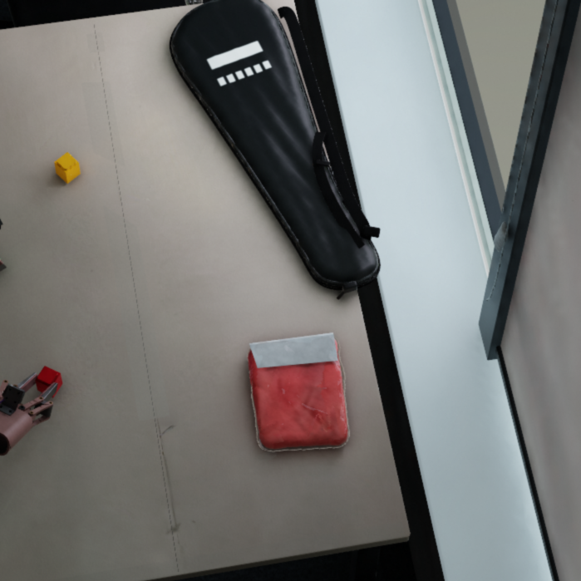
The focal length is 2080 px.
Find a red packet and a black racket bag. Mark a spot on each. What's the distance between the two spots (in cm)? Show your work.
Red packet: pixel (302, 366), depth ≈ 360.5 cm
Black racket bag: pixel (292, 168), depth ≈ 379.3 cm
Difference across the image ≈ 35.9 cm
Depth difference = 379.3 − 360.5 = 18.8 cm
Straight-line distance = √(difference across the image² + depth difference²) = √(35.9² + 18.8²) = 40.5 cm
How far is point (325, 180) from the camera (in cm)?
377.3
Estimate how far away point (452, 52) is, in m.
4.275
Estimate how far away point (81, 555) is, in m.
3.462
